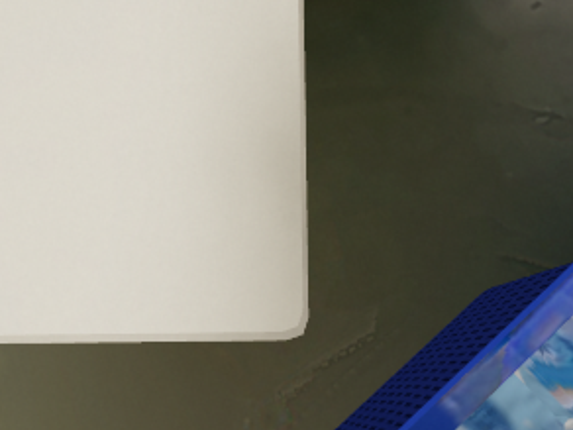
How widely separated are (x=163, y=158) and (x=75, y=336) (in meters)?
0.035

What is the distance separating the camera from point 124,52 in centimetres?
11.3

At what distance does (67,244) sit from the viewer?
111mm

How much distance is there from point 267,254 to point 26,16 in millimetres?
61

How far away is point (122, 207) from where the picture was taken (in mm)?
112

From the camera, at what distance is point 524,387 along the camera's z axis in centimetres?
67.6

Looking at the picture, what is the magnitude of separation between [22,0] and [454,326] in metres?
1.116

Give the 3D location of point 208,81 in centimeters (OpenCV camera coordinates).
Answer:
(-1.4, -2.4, 11.4)

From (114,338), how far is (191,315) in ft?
0.047

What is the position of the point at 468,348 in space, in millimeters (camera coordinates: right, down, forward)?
(255, 189, 937)

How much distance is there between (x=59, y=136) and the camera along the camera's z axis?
0.366 ft

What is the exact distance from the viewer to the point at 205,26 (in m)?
0.114

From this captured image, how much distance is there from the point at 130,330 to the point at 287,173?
39 mm

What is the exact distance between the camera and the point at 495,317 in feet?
3.214

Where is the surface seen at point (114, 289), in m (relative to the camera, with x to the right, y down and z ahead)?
(-0.031, 0.013, 0.112)

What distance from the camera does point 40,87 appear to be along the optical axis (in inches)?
4.39

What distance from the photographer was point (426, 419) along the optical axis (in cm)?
46.2
